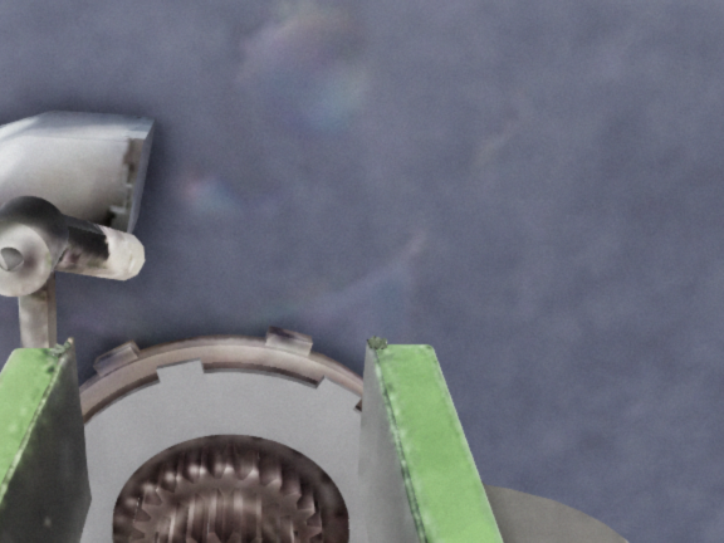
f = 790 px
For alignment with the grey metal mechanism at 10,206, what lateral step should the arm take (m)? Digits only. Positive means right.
-0.033

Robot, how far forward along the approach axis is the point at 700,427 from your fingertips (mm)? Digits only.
90

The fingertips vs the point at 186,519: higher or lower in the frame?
higher

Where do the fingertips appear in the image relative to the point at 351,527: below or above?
above

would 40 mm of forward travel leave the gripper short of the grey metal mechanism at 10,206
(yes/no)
no

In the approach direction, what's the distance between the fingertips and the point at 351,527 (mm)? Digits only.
81

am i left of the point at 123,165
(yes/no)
no

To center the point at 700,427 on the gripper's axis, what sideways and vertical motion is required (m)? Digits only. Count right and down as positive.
0.122, 0.063

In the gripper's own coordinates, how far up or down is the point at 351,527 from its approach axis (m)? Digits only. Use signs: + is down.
0.089

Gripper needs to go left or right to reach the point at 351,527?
right

